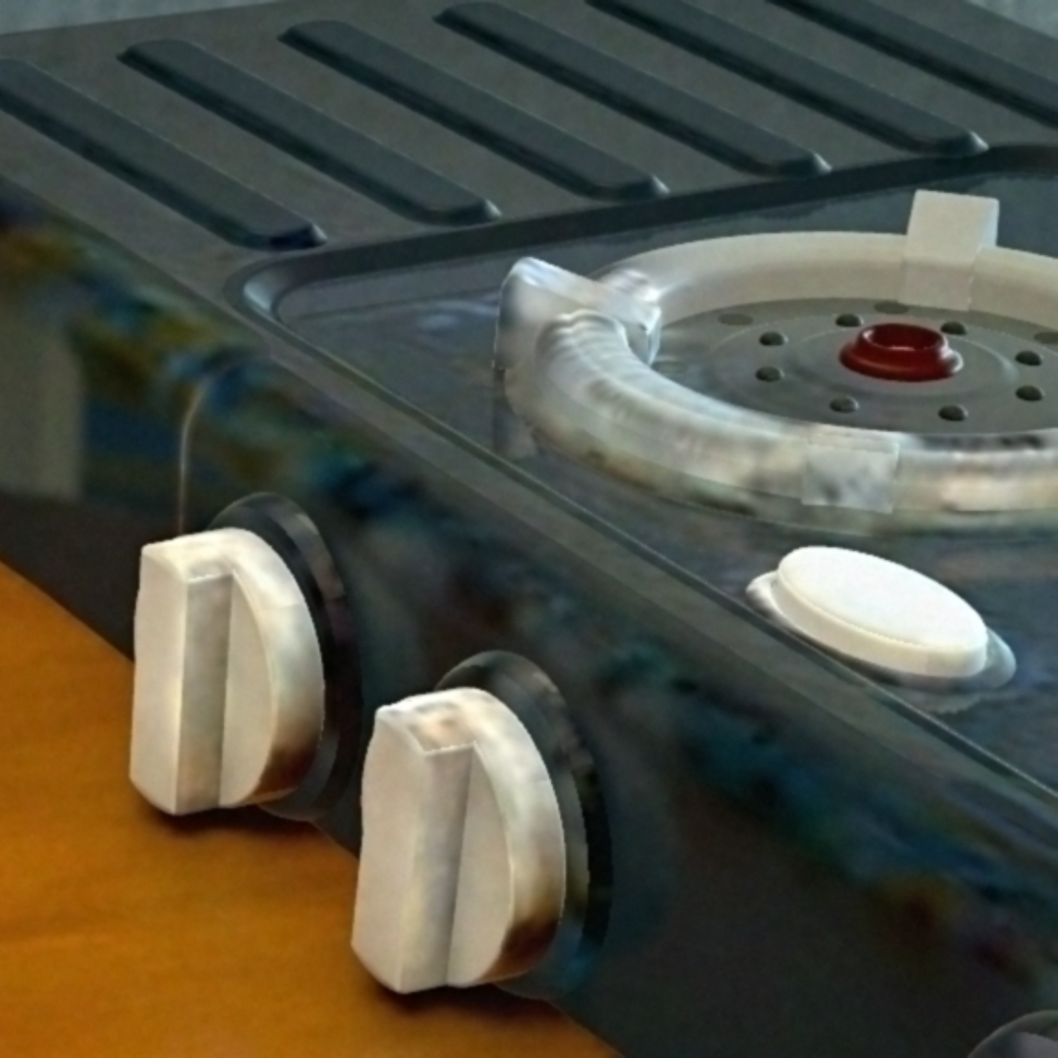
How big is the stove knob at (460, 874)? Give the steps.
Real size ≈ 3.0 cm
Endpoints: (453, 986), (473, 688)
Apparent size = √((473 - 453)² + (986 - 688)²) = 299 px
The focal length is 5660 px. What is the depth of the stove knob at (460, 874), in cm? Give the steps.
Distance = focal length · real size / apparent size = 5660 · 3.0 / 299 = 56.8 cm
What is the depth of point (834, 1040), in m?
0.526
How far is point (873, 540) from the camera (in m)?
0.585
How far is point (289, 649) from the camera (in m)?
0.594
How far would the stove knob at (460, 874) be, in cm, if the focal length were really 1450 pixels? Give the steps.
Distance = focal length · real size / apparent size = 1450 · 3.0 / 299 = 14.5 cm
